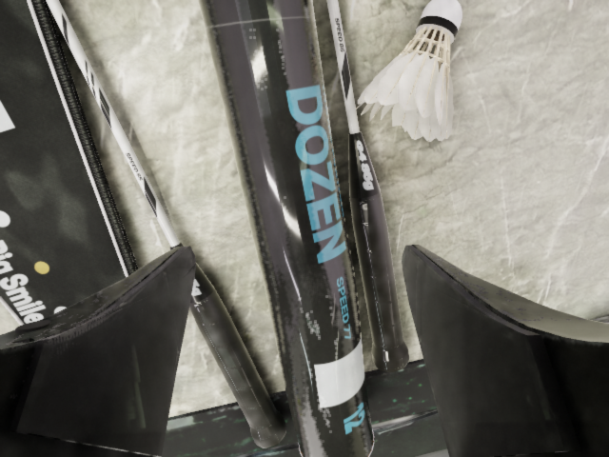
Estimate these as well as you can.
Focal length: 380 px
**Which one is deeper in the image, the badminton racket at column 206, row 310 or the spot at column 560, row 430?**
the badminton racket at column 206, row 310

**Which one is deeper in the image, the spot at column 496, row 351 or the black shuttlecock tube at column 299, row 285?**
the black shuttlecock tube at column 299, row 285

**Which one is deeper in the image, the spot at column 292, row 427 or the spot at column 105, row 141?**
the spot at column 292, row 427

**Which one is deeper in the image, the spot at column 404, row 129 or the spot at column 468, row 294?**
the spot at column 404, row 129

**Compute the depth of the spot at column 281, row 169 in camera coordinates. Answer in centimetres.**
roughly 22.3cm

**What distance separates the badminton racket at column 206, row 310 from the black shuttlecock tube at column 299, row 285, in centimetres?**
roughly 9.3cm

